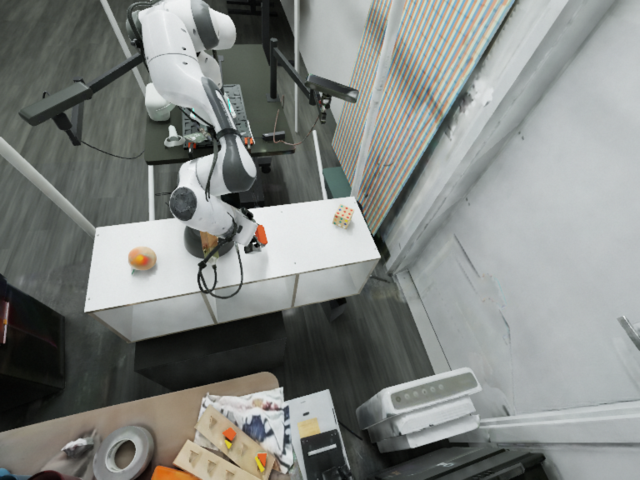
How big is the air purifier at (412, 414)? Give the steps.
Physical span ≈ 52.1 cm
Endpoints: (360, 428), (470, 399)
Span in the image = √((470 − 360)² + (428 − 399)²) = 114 px
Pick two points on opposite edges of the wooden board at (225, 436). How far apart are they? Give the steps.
Physical span ≈ 22.2 cm
Endpoints: (201, 416), (269, 473)
Span in the image = √((269 − 201)² + (473 − 416)²) = 89 px
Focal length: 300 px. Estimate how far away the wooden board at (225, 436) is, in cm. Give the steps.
Depth = focal length × physical span / span in the image = 300 × 22.2 / 89 = 74.8 cm
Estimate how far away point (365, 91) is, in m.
1.778
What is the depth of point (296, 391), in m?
1.547
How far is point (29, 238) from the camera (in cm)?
181.4
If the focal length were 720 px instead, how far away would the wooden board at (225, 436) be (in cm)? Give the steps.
Depth = focal length × physical span / span in the image = 720 × 22.2 / 89 = 179.6 cm
